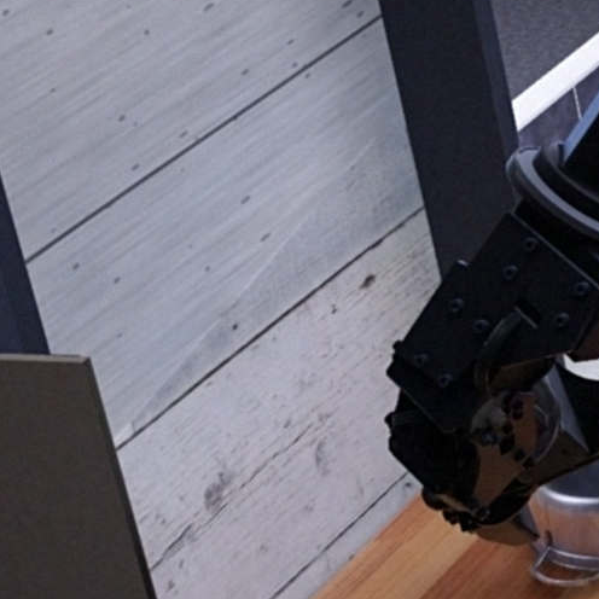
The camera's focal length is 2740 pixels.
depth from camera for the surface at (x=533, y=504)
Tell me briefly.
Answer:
Seen from the camera, the surface at (x=533, y=504) lies at a depth of 114.4 centimeters.
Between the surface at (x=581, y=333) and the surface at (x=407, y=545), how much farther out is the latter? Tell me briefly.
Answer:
The difference in camera distance, the surface at (x=407, y=545) minus the surface at (x=581, y=333), is 31.7 centimeters.
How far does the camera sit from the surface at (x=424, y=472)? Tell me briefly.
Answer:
The camera is separated from the surface at (x=424, y=472) by 94.0 centimeters.
